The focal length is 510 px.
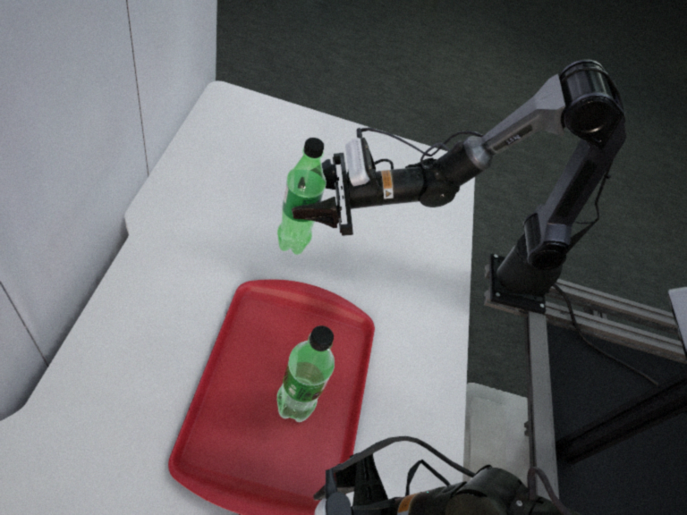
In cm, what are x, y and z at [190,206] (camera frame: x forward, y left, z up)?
(101.8, 30.5, 10.1)

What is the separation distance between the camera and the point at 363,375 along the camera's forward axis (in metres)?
0.87

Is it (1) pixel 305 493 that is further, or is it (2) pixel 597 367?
(2) pixel 597 367

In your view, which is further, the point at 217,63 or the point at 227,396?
the point at 217,63

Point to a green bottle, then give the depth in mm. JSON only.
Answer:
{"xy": [301, 188], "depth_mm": 789}

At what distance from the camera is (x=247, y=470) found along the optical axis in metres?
0.75

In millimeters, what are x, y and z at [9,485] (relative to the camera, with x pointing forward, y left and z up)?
(675, 443, -303)

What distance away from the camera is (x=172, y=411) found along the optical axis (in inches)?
30.60

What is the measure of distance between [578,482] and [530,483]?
493 mm

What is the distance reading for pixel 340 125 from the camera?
127.5cm

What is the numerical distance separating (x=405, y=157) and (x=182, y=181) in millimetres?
537

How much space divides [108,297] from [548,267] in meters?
0.76

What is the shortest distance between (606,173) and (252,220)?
644mm

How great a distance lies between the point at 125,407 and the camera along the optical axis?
0.77 meters

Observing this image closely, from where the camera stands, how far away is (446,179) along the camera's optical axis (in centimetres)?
79.7

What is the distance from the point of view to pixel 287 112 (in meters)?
1.26

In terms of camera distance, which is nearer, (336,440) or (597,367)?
(336,440)

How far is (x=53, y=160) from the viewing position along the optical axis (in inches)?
27.02
